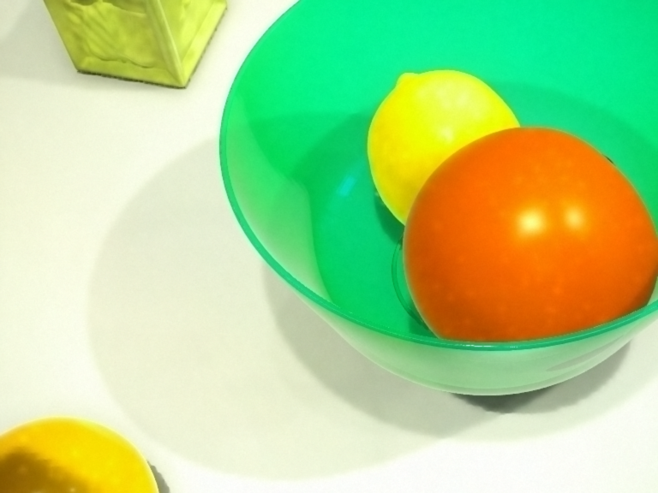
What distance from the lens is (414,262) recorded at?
260mm

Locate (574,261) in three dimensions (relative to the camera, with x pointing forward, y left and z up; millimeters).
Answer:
(237, -63, -4)

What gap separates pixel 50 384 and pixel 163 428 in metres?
0.046

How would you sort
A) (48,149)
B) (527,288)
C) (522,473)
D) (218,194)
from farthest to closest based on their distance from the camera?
(48,149), (218,194), (522,473), (527,288)

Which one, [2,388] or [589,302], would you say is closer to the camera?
[589,302]

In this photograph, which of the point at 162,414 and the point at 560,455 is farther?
the point at 162,414

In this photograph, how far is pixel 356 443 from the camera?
298 millimetres

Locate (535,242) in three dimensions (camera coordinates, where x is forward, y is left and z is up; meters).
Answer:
(0.237, -0.053, 0.001)

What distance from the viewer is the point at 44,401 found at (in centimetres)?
32.0

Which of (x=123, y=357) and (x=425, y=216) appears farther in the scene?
(x=123, y=357)

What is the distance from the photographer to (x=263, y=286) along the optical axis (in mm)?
336

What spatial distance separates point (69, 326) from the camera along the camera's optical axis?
33.6 cm

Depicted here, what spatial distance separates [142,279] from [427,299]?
0.130 m

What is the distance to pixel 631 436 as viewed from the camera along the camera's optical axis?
11.37 inches

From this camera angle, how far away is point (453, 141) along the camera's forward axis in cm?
29.3

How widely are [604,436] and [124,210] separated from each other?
7.76 inches

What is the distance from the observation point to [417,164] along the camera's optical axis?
0.296 metres

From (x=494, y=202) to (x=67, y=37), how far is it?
0.230 meters

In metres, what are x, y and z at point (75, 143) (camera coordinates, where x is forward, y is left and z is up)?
(0.387, 0.106, 0.043)

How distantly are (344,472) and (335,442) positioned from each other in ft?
0.035

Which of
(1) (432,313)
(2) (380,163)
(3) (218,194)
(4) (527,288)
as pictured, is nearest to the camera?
(4) (527,288)

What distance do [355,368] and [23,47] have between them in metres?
0.229

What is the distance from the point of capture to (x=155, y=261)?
348 millimetres
